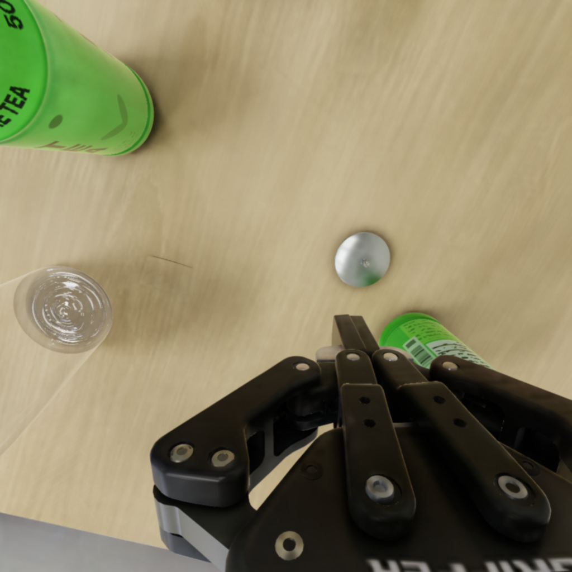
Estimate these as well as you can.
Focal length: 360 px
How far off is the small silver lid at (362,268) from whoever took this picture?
around 31.9 cm

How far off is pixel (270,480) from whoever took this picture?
around 40.6 cm

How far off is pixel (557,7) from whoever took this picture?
around 27.7 cm

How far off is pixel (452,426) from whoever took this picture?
around 8.4 cm

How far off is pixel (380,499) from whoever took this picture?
around 6.6 cm

